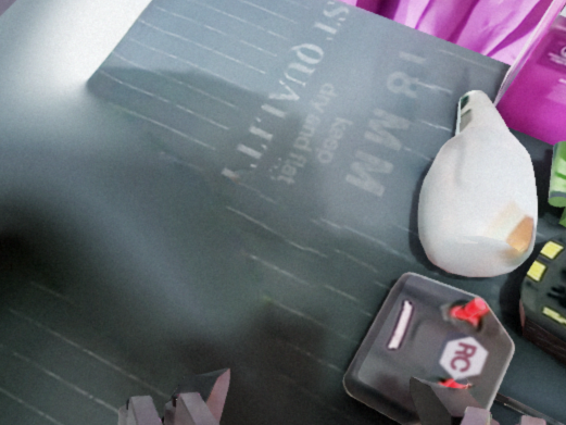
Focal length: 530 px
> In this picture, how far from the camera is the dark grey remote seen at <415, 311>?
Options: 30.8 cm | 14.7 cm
30.8 cm
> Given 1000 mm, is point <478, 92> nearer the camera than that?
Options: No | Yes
Yes
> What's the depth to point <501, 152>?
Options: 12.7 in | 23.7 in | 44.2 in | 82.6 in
12.7 in
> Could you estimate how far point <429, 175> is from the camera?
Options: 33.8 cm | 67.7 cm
33.8 cm
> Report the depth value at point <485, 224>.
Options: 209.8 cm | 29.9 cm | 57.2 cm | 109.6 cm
29.9 cm
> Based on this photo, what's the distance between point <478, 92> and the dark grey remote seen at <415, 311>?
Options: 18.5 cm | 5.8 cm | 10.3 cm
18.5 cm
